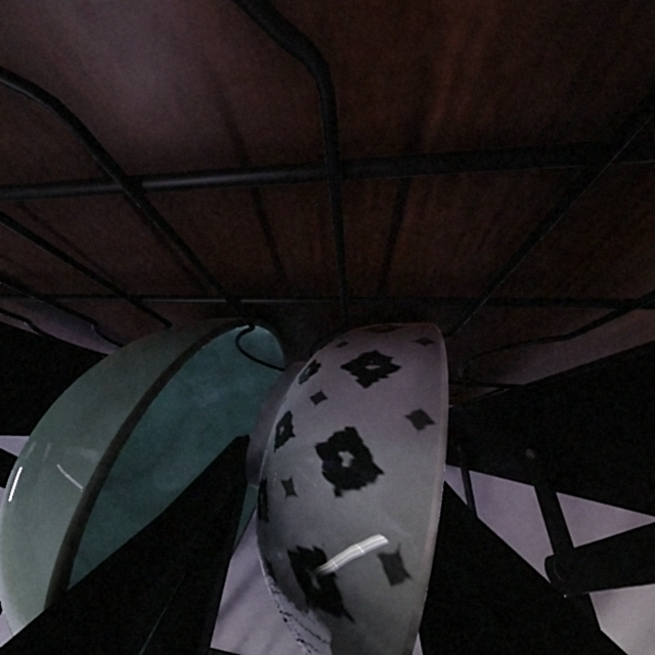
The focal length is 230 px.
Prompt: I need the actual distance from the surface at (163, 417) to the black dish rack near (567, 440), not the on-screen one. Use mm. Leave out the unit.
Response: 198

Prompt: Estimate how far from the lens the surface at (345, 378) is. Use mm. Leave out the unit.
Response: 59

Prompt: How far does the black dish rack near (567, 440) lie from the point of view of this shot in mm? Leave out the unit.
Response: 106

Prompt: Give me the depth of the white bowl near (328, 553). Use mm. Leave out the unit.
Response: 44

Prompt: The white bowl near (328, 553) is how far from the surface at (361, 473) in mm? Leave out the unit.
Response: 16

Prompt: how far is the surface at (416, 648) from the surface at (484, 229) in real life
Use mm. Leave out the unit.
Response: 316

